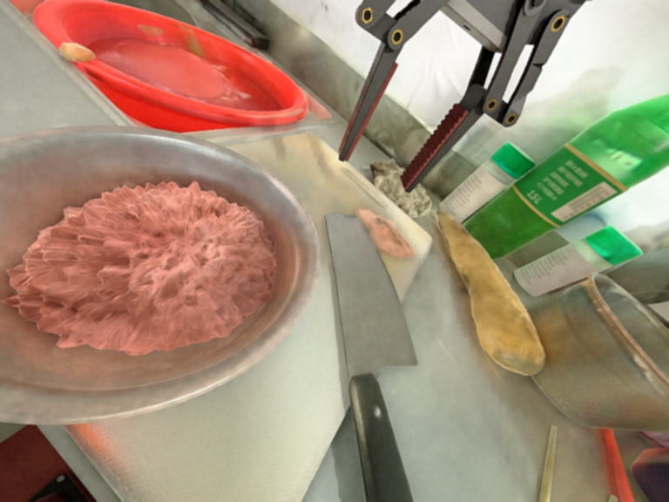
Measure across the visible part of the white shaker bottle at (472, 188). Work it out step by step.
Real size ≈ 5.9 cm
Edge pixels: (464, 180), (485, 203)
Size in the image = √((485 − 464)² + (203 − 180)²) = 31 px
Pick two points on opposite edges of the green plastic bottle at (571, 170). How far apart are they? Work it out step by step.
Real size ≈ 10.3 cm
Edge pixels: (559, 148), (593, 209)
Size in the image = √((593 − 559)² + (209 − 148)²) = 70 px
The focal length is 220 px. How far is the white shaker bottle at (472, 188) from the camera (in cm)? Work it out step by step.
Depth = focal length × real size / size in the image = 220 × 5.9 / 31 = 41.9 cm
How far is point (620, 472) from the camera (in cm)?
26.6
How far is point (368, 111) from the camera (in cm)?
15.6
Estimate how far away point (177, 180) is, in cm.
18.4
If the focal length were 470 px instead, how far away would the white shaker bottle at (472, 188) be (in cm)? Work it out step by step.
Depth = focal length × real size / size in the image = 470 × 5.9 / 31 = 89.5 cm
